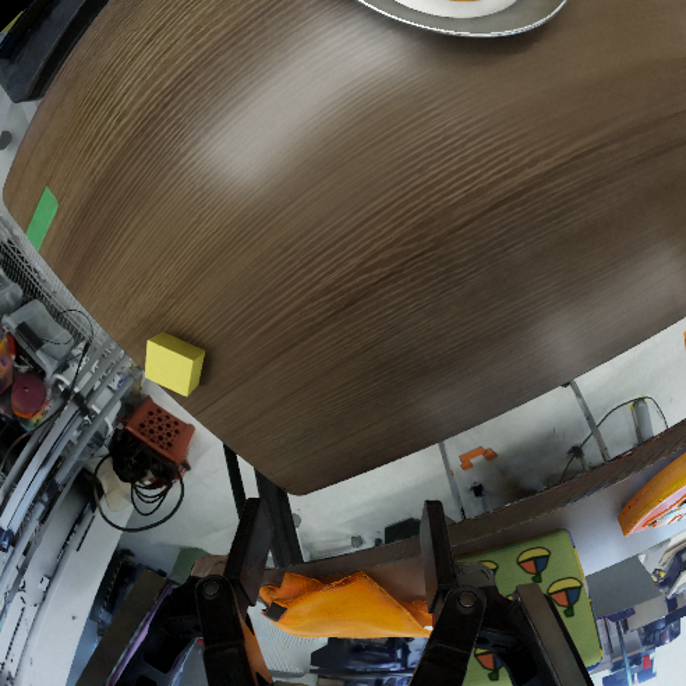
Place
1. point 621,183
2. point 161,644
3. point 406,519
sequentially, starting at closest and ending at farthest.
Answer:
point 161,644 → point 621,183 → point 406,519

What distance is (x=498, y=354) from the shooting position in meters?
0.240

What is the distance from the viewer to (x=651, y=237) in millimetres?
172

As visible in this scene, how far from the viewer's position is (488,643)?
6.8 centimetres

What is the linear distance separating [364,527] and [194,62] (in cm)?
188.0

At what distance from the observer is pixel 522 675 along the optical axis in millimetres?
60

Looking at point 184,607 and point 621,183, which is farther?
point 621,183

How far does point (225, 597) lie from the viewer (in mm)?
77

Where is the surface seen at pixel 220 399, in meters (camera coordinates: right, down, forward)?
(-0.107, 0.047, 0.292)

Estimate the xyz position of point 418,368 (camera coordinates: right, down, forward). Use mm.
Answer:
(56, 19, 254)

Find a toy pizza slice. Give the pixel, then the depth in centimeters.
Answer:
[672, 501], 10.5 centimeters

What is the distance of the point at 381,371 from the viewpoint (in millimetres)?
259

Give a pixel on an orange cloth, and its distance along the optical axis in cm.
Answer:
[289, 612], 18.5 cm

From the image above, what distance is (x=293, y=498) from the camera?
1556 millimetres

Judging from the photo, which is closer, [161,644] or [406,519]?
[161,644]

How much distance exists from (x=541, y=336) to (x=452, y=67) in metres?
0.190

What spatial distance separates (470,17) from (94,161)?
258mm

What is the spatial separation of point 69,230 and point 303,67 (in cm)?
21.6

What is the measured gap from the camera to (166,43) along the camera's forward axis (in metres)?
0.148
